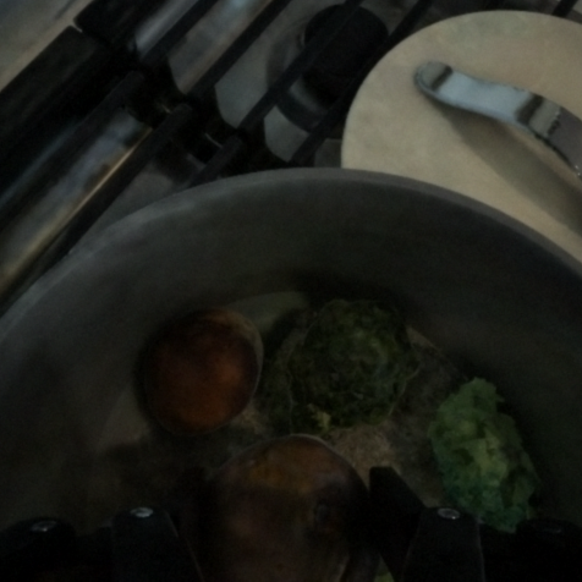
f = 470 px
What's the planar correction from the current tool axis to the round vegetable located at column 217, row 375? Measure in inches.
Left by 1.0 inches and up by 1.4 inches.
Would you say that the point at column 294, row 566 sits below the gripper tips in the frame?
Yes.
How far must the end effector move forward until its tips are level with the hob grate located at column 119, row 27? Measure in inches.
~4.2 inches.
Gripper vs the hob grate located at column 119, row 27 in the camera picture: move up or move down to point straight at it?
Up.
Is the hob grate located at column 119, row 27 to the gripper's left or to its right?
Left.
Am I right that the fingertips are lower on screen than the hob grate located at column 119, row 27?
Yes.
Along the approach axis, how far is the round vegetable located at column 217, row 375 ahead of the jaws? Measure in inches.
~1.0 inches.
